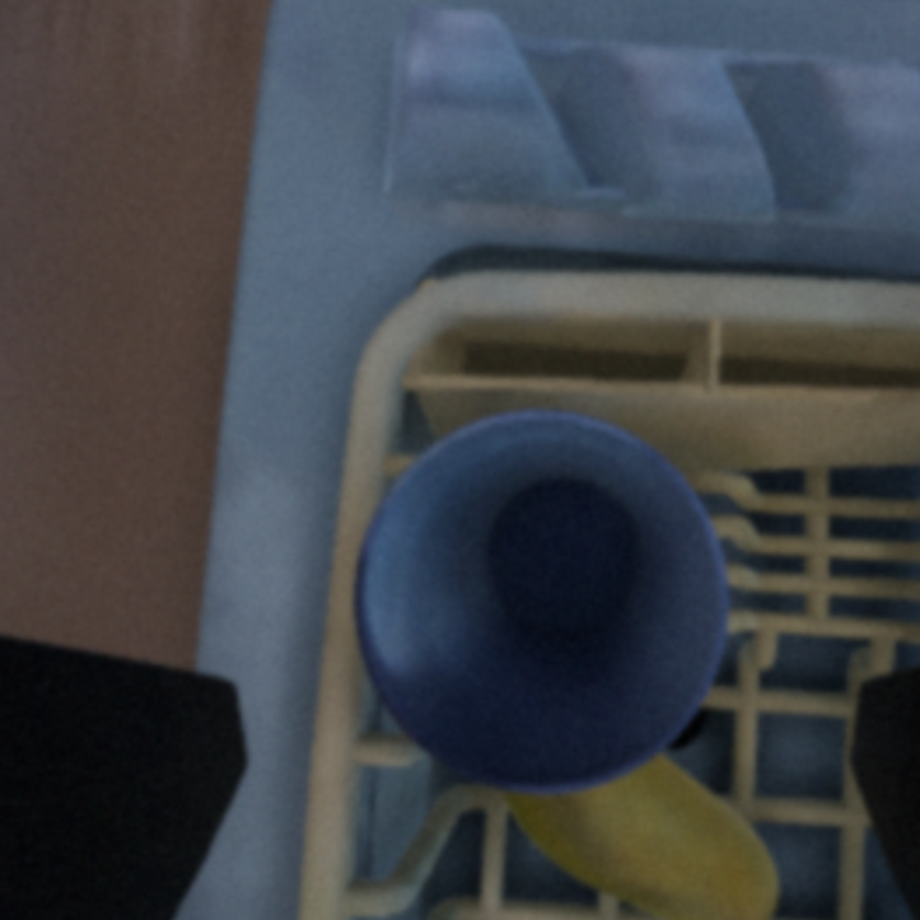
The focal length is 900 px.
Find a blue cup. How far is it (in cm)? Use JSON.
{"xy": [519, 641], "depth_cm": 17.2}
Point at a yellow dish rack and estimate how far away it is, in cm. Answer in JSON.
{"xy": [498, 348], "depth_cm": 19.6}
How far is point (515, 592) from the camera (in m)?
0.18
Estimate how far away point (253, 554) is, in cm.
16.0
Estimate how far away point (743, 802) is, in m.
0.20
